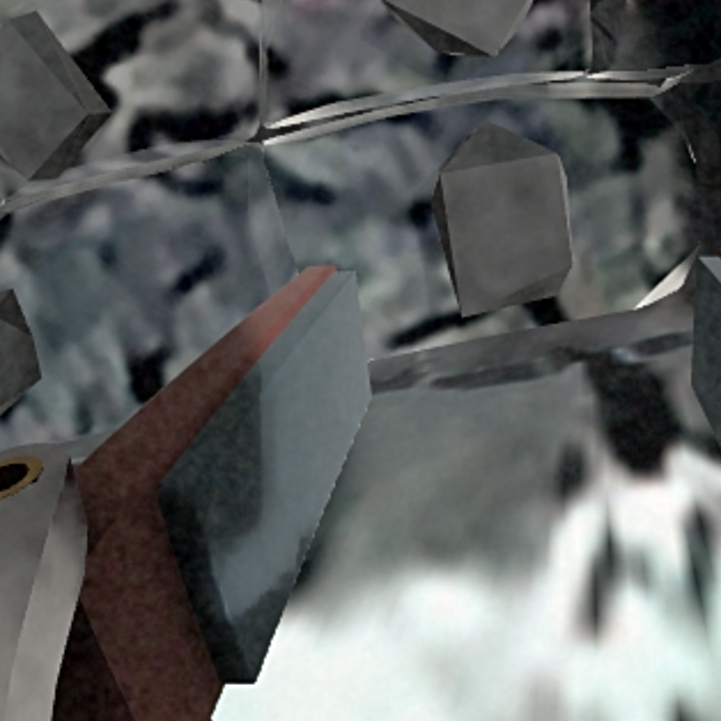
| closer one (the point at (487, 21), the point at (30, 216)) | The point at (487, 21) |
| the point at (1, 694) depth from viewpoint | 2.7 cm |
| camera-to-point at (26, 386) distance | 17.5 cm |
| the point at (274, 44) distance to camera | 16.2 cm |
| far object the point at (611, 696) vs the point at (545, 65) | The point at (545, 65) |
